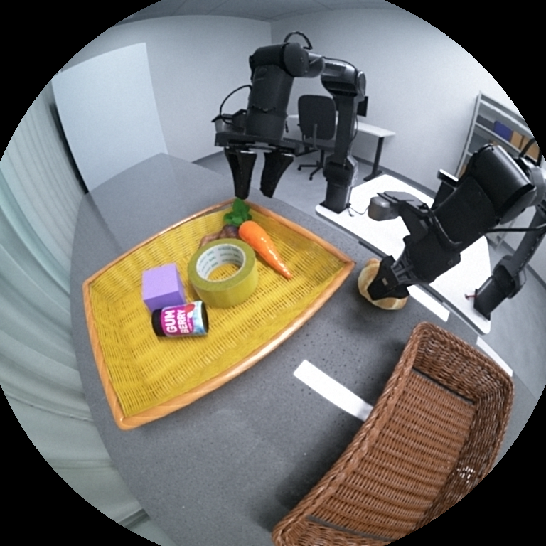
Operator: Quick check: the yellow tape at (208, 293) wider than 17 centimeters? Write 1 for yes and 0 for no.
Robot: 0
